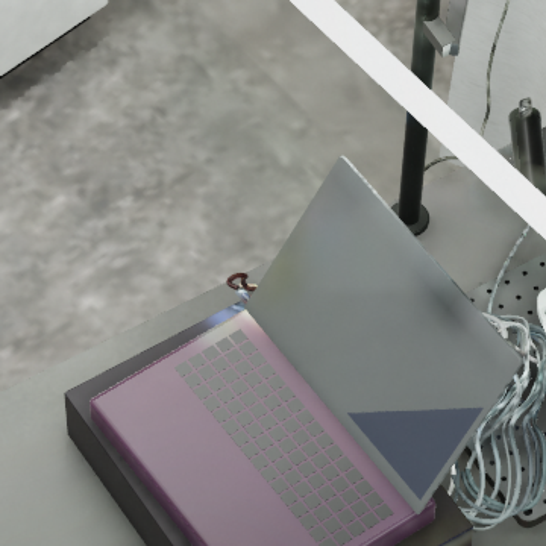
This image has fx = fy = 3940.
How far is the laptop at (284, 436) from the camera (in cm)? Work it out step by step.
Actual size ≈ 41.5 cm
Endpoints: (184, 535), (450, 276)
Apparent size = √((450 − 184)² + (535 − 276)²) = 371 px
Distance = focal length × actual size ÷ apparent size = 3940 × 41.5 ÷ 371 = 440.7 cm
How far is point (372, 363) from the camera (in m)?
4.443
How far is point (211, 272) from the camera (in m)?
5.775
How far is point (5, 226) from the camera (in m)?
5.805
